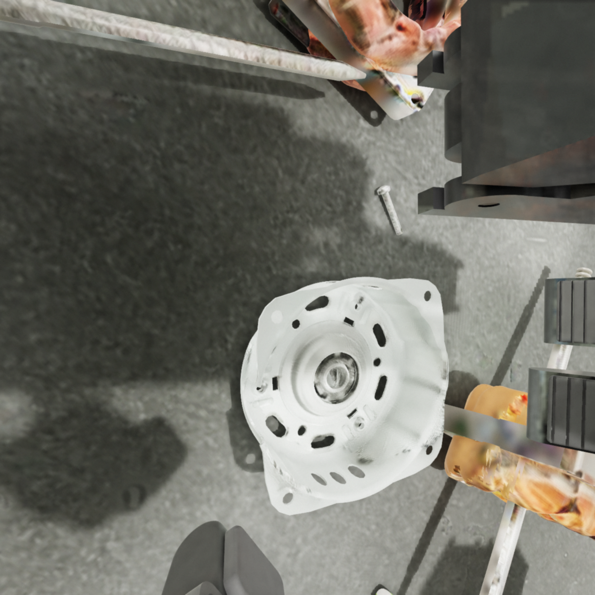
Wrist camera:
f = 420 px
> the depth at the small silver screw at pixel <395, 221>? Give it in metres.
0.189 metres
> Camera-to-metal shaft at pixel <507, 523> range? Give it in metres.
0.189 metres
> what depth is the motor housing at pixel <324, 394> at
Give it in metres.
0.170 metres
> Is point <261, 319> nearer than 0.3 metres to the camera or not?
yep
